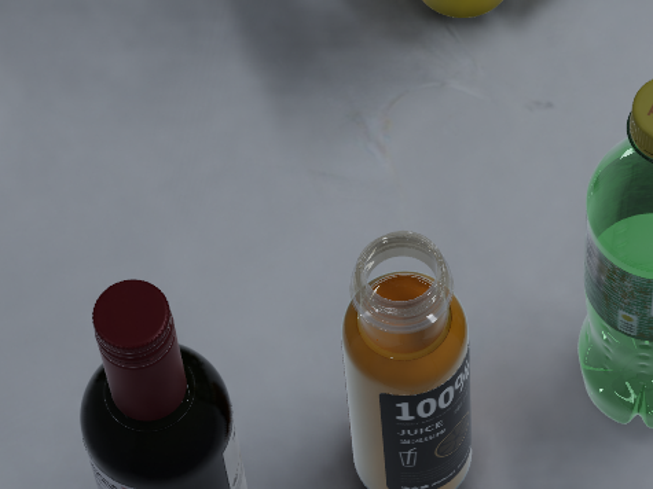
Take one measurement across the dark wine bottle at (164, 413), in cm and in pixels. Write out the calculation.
Physical size: about 6.0 cm
Edges: (81, 429), (230, 401)
Apparent size = sqrt((230 - 81)^2 + (429 - 401)^2) = 152 px
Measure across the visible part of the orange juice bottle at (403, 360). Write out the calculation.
Physical size: about 5.3 cm
Edges: (343, 362), (469, 358)
Apparent size = sqrt((469 - 343)^2 + (362 - 358)^2) = 126 px
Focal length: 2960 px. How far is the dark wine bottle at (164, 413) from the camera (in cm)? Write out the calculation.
Distance = focal length * physical size / apparent size = 2960 * 6.0 / 152 = 116.8 cm
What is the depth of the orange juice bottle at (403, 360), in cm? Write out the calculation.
Distance = focal length * physical size / apparent size = 2960 * 5.3 / 126 = 124.5 cm
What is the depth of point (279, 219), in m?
1.395
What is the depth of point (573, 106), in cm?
142.2
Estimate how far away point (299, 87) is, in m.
1.431
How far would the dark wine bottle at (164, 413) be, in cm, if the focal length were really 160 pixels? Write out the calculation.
Distance = focal length * physical size / apparent size = 160 * 6.0 / 152 = 6.3 cm
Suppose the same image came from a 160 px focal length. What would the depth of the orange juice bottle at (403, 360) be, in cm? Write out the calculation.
Distance = focal length * physical size / apparent size = 160 * 5.3 / 126 = 6.7 cm
